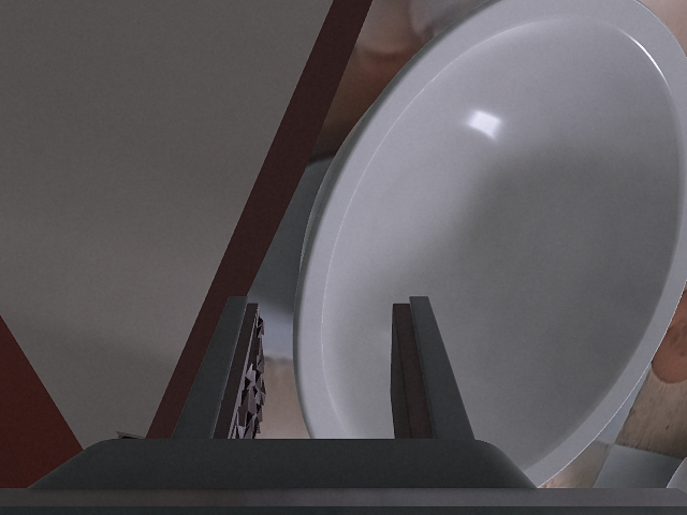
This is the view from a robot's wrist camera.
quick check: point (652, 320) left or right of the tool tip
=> right
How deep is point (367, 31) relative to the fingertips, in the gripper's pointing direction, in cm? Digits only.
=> 7.6
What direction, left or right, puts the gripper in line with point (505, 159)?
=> right
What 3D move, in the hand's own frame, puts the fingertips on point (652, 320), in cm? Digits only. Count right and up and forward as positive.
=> (9.4, -3.6, 8.0)
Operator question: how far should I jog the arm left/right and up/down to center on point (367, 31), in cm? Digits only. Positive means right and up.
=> (0.9, 4.7)
